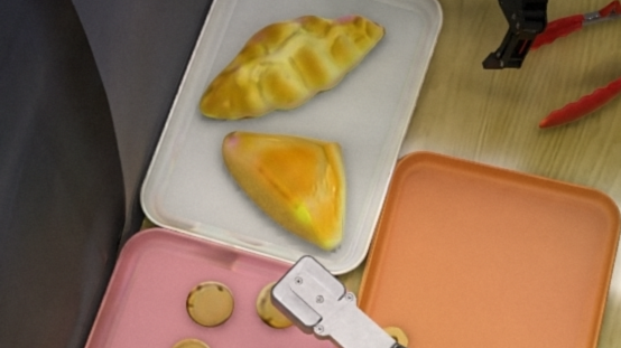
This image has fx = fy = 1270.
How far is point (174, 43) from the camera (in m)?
1.154
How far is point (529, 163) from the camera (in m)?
1.186
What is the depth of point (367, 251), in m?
1.144
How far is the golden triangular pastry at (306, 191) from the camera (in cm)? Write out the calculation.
Actual span ~ 9.8 cm
Opposite edges: (241, 187), (347, 195)
Apparent span = sqrt((347 - 241)**2 + (195 - 187)**2) = 106 px
Distance = focal length * actual span / apparent span = 1270 * 9.8 / 106 = 117.4 cm
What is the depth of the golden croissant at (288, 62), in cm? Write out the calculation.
Actual span ~ 18.0 cm
Opposite edges: (200, 111), (368, 19)
Apparent span = sqrt((368 - 200)**2 + (111 - 19)**2) = 192 px
Distance = focal length * actual span / apparent span = 1270 * 18.0 / 192 = 119.1 cm
